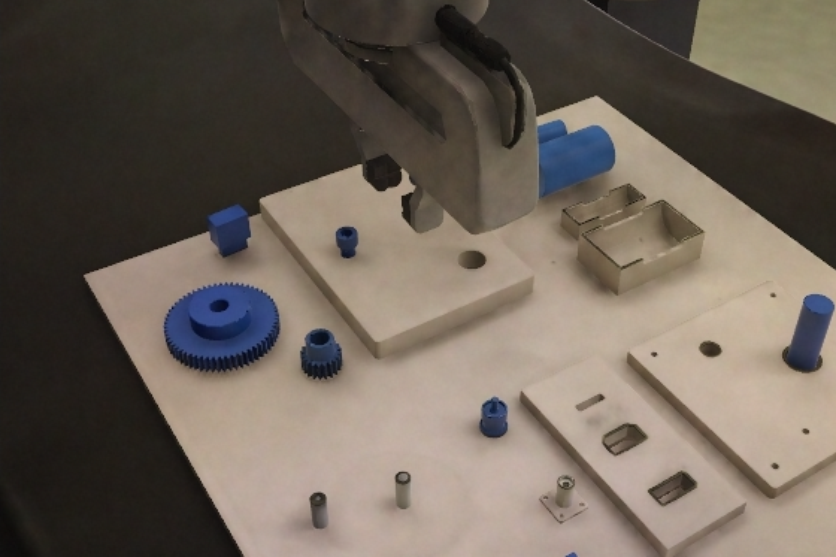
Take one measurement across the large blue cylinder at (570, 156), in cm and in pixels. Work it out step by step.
True size ≈ 3.2 cm
Edges: (562, 135), (580, 182)
Size in the image = √((580 − 562)² + (182 − 135)²) = 50 px
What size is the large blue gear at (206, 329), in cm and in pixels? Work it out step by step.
True size ≈ 6.2 cm
Edges: (164, 335), (278, 319)
Size in the image = √((278 − 164)² + (335 − 319)²) = 115 px
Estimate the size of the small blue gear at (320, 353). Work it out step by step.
True size ≈ 2.5 cm
Edges: (318, 328), (322, 376)
Size in the image = √((322 − 318)² + (376 − 328)²) = 48 px
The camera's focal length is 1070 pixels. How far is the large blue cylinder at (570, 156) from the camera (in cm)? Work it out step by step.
Distance = focal length × true size / size in the image = 1070 × 3.2 / 50 = 68.5 cm
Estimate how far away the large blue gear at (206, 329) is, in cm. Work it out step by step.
Distance = focal length × true size / size in the image = 1070 × 6.2 / 115 = 57.7 cm
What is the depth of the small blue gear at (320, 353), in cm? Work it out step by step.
Distance = focal length × true size / size in the image = 1070 × 2.5 / 48 = 55.7 cm
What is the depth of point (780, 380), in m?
0.568
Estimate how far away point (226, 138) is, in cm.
75.6
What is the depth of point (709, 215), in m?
0.689
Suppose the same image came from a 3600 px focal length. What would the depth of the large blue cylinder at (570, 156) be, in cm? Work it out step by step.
Distance = focal length × true size / size in the image = 3600 × 3.2 / 50 = 230.4 cm
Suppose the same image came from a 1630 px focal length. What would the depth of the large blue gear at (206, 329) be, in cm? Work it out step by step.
Distance = focal length × true size / size in the image = 1630 × 6.2 / 115 = 87.9 cm
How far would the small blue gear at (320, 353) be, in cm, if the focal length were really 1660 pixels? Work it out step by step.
Distance = focal length × true size / size in the image = 1660 × 2.5 / 48 = 86.5 cm
